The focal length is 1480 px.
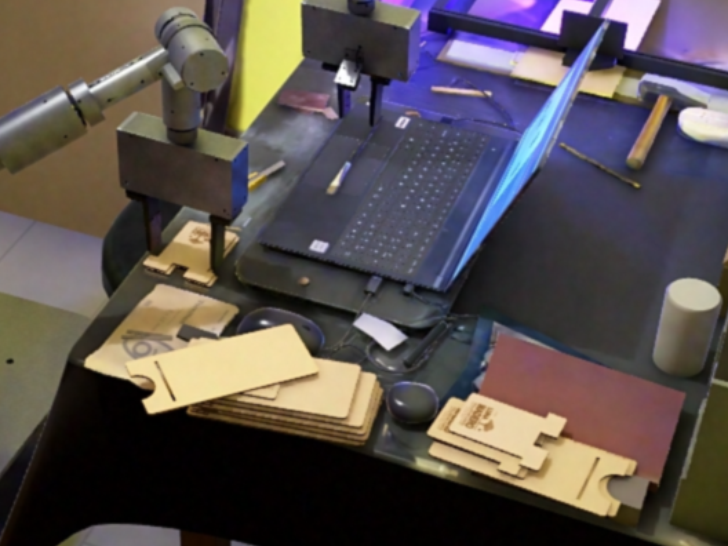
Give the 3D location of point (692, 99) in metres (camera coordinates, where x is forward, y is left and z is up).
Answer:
(2.154, -0.476, 0.250)

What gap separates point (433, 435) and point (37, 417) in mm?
925

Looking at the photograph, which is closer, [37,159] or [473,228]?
[37,159]

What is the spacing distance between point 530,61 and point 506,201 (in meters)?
0.596

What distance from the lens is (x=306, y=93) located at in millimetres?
2159

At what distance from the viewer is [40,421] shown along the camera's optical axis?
7.450 ft

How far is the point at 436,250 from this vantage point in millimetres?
1833

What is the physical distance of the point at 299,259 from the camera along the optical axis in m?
1.824

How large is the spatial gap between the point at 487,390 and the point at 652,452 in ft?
0.631

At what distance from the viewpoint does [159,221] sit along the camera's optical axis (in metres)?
1.824

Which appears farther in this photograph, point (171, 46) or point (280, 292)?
point (280, 292)

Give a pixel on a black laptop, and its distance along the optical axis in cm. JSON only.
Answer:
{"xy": [433, 213], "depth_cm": 189.5}

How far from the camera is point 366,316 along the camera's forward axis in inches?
68.58

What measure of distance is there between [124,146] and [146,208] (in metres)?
0.090

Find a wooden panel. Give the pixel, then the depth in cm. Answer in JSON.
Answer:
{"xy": [320, 392], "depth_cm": 160.6}

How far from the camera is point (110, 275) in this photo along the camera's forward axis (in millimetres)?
2291

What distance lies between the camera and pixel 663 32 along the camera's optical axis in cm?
236.3

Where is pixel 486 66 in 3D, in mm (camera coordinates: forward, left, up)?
(2247, -184, 311)

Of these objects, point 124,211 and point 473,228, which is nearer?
point 473,228
